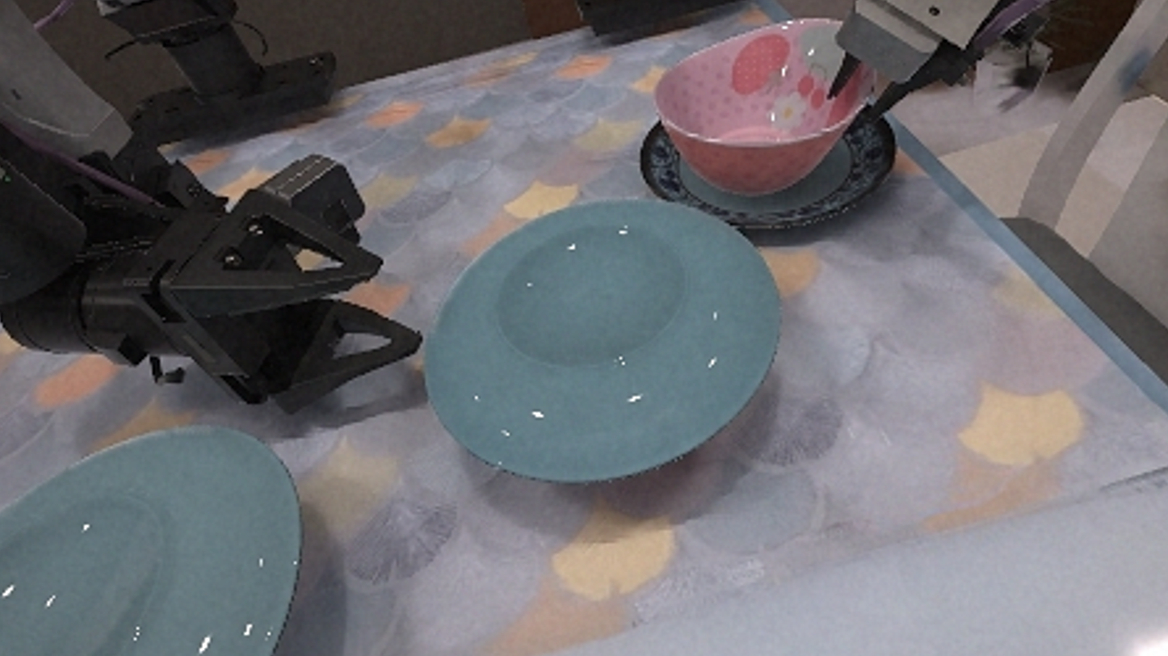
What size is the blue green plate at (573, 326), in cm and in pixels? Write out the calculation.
Actual size ≈ 17.2 cm
Edges: (428, 398), (774, 283)
Size in pixels = √((774 − 428)² + (398 − 283)²) = 365 px
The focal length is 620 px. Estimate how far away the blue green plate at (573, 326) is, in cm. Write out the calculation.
Distance = focal length × actual size / size in pixels = 620 × 17.2 / 365 = 29.2 cm
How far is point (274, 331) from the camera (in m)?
0.340
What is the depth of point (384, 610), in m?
0.277
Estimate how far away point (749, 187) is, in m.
0.410
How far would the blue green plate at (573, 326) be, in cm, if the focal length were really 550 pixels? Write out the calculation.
Distance = focal length × actual size / size in pixels = 550 × 17.2 / 365 = 25.9 cm
